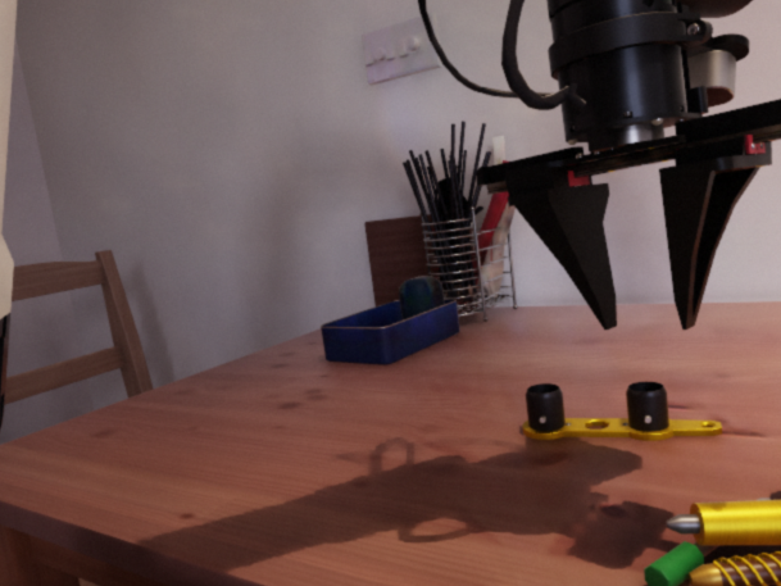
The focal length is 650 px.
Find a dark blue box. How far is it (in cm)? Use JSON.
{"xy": [343, 345], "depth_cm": 80.2}
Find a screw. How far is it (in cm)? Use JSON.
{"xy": [773, 567], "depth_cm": 28.2}
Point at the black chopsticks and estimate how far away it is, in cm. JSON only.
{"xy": [453, 167], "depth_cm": 92.1}
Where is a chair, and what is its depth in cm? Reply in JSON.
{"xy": [134, 368], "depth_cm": 133.1}
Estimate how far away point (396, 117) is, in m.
1.120
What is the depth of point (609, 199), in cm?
95.2
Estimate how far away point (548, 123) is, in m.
0.980
